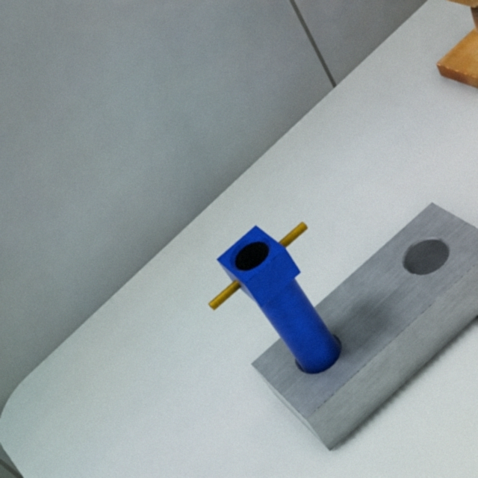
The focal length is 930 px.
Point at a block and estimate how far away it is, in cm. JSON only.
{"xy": [367, 315], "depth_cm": 53.9}
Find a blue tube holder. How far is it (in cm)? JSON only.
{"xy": [267, 281], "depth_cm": 47.4}
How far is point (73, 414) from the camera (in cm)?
64.9
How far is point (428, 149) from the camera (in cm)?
66.4
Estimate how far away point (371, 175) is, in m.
0.673
